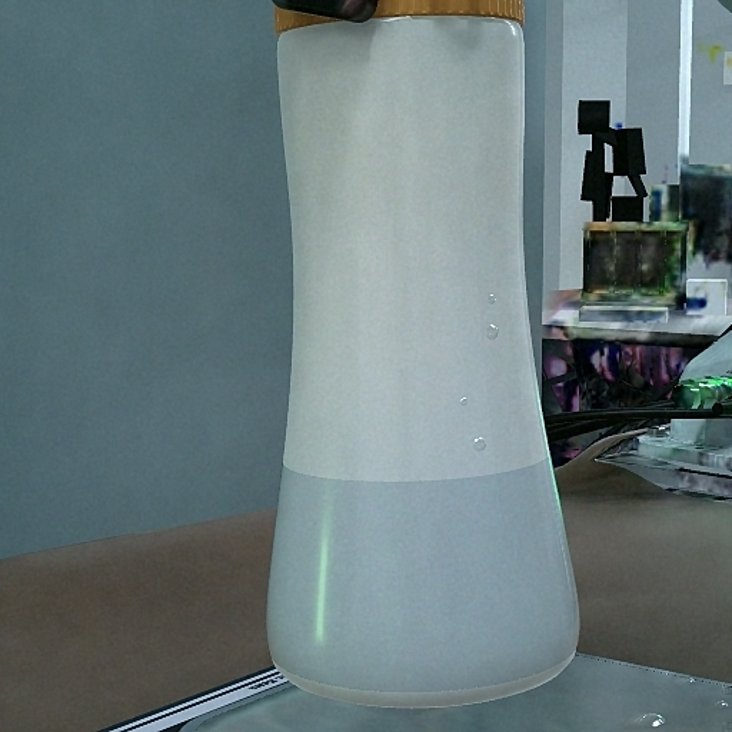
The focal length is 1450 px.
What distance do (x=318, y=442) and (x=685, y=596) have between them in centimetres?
41.3

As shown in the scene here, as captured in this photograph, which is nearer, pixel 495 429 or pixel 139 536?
pixel 495 429

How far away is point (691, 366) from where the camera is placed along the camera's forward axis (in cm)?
97.4

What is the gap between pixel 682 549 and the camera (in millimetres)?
767

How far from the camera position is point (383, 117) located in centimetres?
28.6

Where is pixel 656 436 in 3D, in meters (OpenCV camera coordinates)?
(0.201, 0.049, 0.998)

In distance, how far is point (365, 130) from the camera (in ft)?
0.943

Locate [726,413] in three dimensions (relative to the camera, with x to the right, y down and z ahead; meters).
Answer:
(0.215, 0.029, 0.862)

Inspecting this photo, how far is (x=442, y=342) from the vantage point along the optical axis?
0.292 m

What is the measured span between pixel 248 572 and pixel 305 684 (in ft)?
1.310

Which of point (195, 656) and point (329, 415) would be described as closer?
point (329, 415)

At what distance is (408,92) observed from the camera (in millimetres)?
285

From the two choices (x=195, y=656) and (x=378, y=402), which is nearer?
(x=378, y=402)

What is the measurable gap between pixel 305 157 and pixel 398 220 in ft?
0.082

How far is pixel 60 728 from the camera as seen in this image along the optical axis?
49.7cm

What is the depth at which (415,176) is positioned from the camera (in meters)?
0.288

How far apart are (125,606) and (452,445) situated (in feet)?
1.248
